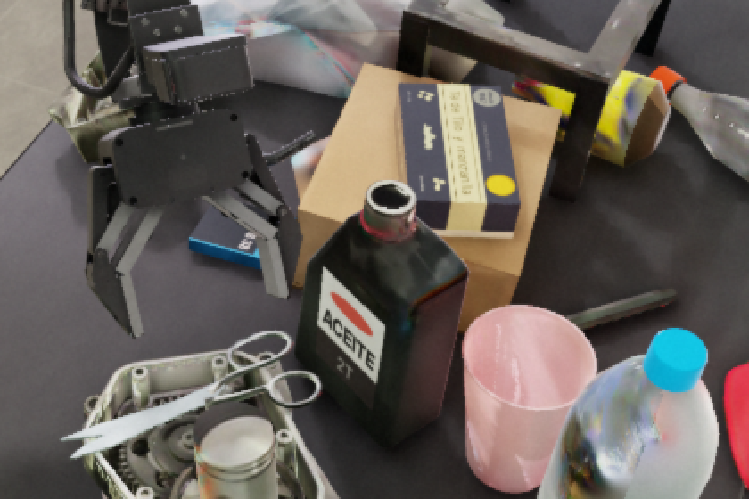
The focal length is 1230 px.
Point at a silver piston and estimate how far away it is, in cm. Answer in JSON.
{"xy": [222, 471], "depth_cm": 71.4}
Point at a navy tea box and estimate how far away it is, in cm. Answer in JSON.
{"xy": [448, 138], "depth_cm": 105.2}
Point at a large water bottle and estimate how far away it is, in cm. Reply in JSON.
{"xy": [642, 489], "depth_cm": 69.0}
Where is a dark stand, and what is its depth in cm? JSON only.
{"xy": [468, 38], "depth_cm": 112.2}
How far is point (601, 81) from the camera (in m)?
1.084
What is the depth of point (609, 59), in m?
1.099
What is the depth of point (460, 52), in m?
1.136
